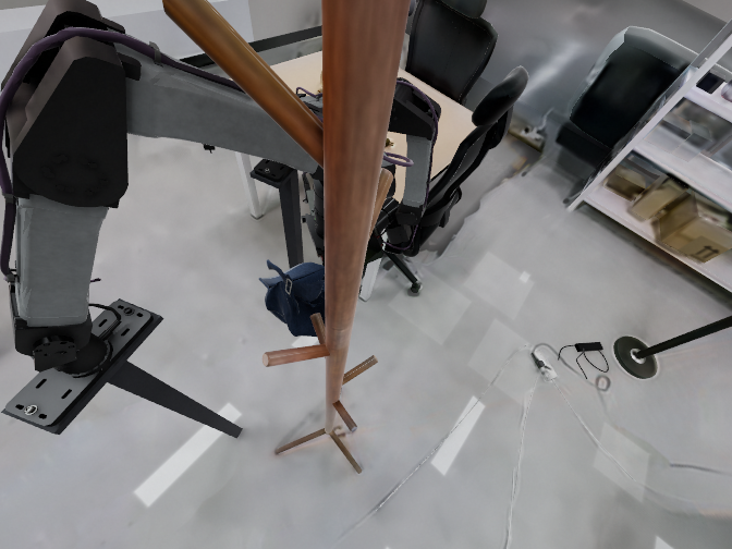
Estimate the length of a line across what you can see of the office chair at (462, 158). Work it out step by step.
True size ≈ 106.1 cm
Opposite edges: (400, 270), (511, 70)
Apparent size = √((511 - 400)² + (270 - 70)²) = 229 px
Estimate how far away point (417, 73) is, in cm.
179.1
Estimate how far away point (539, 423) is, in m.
1.63
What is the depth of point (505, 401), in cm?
165.2
